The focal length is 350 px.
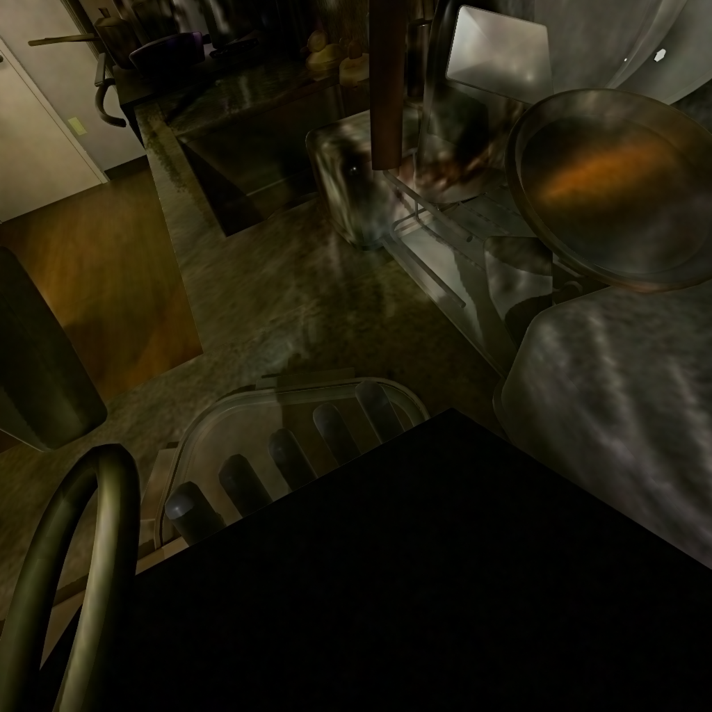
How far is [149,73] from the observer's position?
102.9 centimetres

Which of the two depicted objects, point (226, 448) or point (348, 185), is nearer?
point (226, 448)

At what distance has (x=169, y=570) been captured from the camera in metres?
0.098

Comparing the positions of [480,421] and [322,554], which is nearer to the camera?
[322,554]

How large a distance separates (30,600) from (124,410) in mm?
294

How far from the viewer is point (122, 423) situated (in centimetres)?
31.2

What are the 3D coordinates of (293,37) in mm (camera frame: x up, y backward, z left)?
(870, -944, 170)

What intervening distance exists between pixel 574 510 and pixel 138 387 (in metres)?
0.370

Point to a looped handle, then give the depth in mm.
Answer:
(92, 650), 55 mm

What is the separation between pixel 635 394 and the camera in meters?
0.153

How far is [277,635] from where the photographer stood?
0.214 ft

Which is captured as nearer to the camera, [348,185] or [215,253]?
[348,185]

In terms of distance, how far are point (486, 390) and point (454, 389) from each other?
2.4cm

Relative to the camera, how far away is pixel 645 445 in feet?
0.463

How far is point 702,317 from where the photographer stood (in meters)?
0.169

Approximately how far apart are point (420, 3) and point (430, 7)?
12.5 cm

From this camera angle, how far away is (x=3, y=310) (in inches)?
2.66

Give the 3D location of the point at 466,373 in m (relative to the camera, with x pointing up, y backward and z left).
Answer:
(-0.014, -0.278, -0.089)
